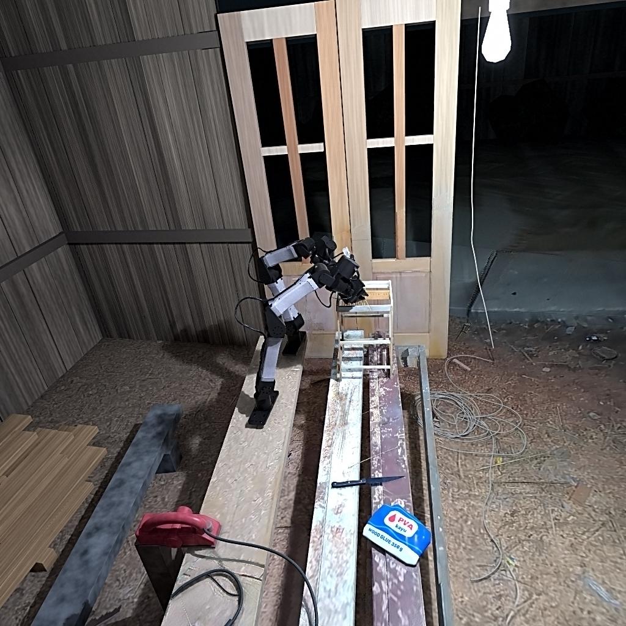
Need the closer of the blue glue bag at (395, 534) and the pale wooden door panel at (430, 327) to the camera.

The blue glue bag

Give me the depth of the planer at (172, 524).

~1.51 metres

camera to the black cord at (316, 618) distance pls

~1.24 metres

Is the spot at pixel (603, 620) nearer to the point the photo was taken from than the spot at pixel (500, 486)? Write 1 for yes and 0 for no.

1

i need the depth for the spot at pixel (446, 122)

~2.51 metres

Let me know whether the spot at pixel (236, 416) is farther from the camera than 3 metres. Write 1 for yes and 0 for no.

0

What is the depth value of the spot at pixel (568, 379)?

~2.86 metres

